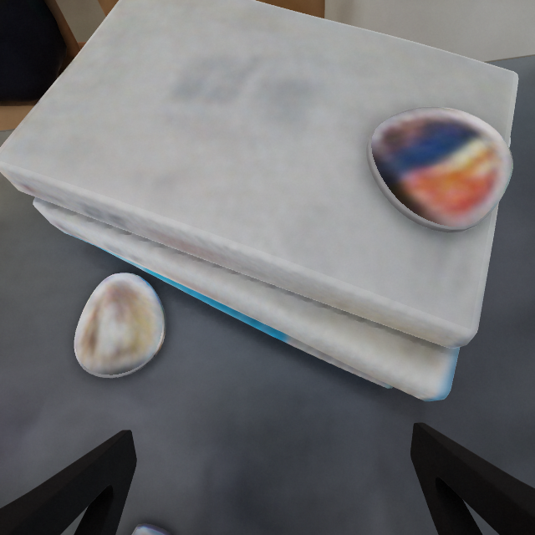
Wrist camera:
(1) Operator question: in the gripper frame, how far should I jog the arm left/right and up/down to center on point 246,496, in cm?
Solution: It's 1 cm to the left and 9 cm down.
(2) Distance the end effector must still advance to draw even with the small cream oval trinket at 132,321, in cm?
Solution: Looks like 10 cm.
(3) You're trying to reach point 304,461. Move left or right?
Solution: I'd say right.
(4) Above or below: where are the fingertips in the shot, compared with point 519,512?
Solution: The fingertips appear above point 519,512 in the shot.
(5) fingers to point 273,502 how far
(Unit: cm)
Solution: The fingertips are 10 cm from point 273,502.
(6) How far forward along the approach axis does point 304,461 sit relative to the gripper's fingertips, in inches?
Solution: Roughly 2 in.
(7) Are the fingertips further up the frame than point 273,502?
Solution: Yes.
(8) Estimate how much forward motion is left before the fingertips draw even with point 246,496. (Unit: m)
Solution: 0.05 m along the approach axis.
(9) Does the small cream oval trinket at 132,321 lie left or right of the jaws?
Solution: Pretty sure it's left.
